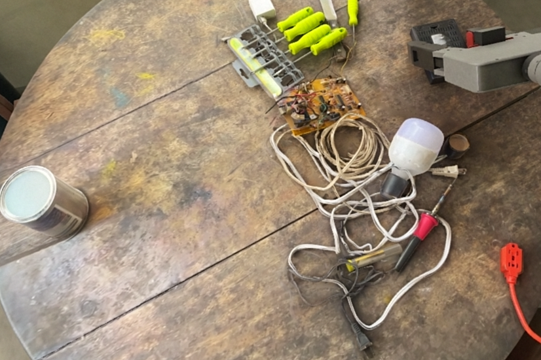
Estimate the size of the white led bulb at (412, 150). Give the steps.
True size ~ 9.4 cm
Edges: (402, 168), (429, 123)
Apparent size = sqrt((429 - 402)**2 + (168 - 123)**2) = 52 px
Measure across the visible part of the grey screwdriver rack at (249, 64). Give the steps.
True size ~ 10.4 cm
Edges: (243, 80), (277, 48)
Apparent size = sqrt((277 - 243)**2 + (80 - 48)**2) = 47 px
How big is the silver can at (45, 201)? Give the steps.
True size ~ 16.0 cm
Edges: (3, 184), (86, 218)
Apparent size = sqrt((86 - 3)**2 + (218 - 184)**2) = 90 px
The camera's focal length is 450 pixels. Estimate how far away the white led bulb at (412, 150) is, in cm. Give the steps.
Depth = focal length * true size / apparent size = 450 * 9.4 / 52 = 81.3 cm
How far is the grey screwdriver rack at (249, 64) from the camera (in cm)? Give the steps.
Depth = focal length * true size / apparent size = 450 * 10.4 / 47 = 99.6 cm
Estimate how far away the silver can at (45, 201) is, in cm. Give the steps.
Depth = focal length * true size / apparent size = 450 * 16.0 / 90 = 80.0 cm
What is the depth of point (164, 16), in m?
1.088
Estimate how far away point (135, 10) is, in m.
1.106
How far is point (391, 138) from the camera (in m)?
0.887
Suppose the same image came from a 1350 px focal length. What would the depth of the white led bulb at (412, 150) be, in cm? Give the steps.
Depth = focal length * true size / apparent size = 1350 * 9.4 / 52 = 244.0 cm
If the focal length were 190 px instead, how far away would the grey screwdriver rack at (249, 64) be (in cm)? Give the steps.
Depth = focal length * true size / apparent size = 190 * 10.4 / 47 = 42.0 cm
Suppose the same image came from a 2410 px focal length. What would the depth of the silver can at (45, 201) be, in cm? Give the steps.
Depth = focal length * true size / apparent size = 2410 * 16.0 / 90 = 428.4 cm
